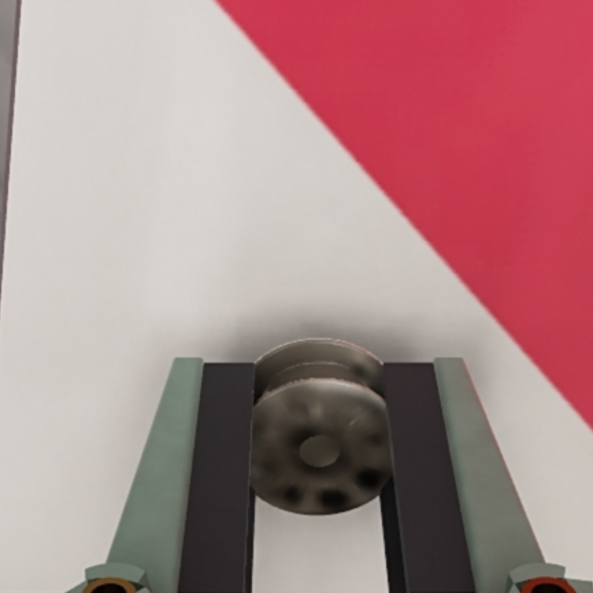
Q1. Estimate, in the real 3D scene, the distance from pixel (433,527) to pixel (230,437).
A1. ~0.032 m

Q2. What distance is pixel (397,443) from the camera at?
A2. ~0.161 m

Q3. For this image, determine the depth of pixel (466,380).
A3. ~0.173 m

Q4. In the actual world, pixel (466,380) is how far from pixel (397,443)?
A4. ~0.018 m

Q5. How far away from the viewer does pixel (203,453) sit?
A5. ~0.158 m

